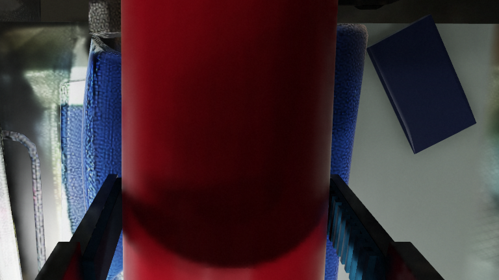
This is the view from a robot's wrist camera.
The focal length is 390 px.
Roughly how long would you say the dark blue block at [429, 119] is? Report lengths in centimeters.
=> Around 6.5cm, longest side.
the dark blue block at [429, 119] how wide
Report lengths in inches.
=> Something like 1.4in.
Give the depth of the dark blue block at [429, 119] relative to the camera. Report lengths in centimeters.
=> About 20.8cm.
